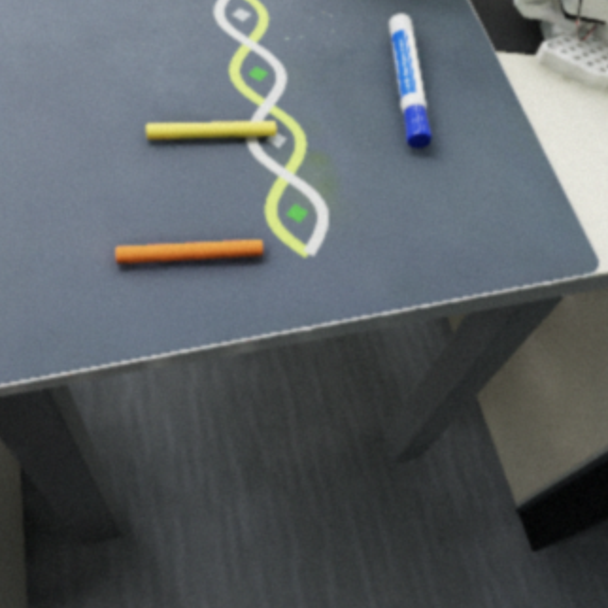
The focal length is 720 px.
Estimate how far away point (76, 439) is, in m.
0.644
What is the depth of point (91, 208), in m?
0.419
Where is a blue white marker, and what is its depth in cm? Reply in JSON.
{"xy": [405, 42], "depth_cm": 52.9}
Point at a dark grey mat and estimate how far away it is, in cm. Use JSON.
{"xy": [388, 236], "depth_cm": 45.4}
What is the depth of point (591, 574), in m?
1.105
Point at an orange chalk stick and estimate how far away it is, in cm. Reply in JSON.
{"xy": [238, 246], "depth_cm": 41.6}
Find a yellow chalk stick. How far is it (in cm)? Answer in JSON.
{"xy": [261, 127], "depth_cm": 46.7}
